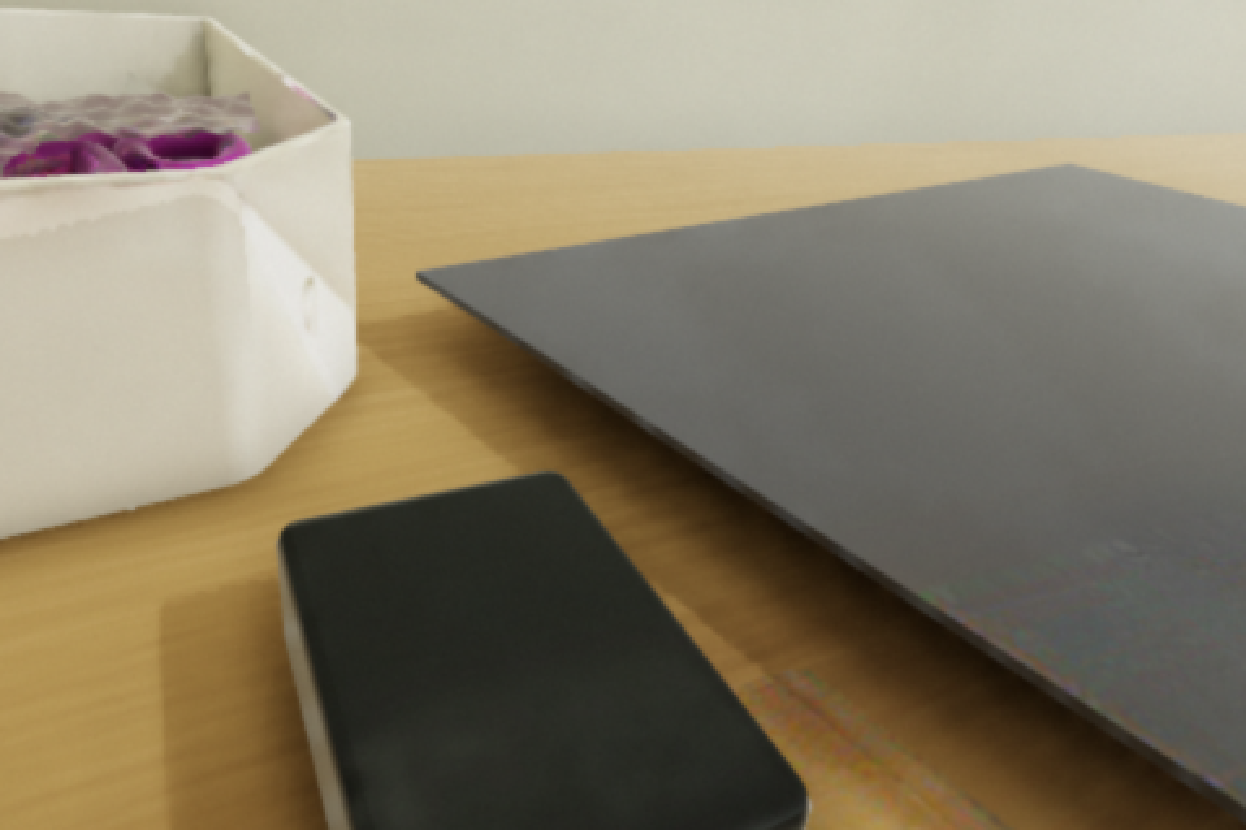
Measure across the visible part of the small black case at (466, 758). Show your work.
Physical size ≈ 4.4 cm
Endpoints: (320, 792), (735, 696)
Size in the image = √((735 − 320)² + (792 − 696)²) = 426 px
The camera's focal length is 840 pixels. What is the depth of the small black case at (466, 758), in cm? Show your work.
Distance = focal length × physical size ÷ size in the image = 840 × 4.4 ÷ 426 = 8.7 cm
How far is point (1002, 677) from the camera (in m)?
0.127
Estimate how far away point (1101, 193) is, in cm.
33.7
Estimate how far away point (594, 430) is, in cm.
17.8
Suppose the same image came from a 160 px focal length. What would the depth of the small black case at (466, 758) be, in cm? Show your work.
Distance = focal length × physical size ÷ size in the image = 160 × 4.4 ÷ 426 = 1.7 cm
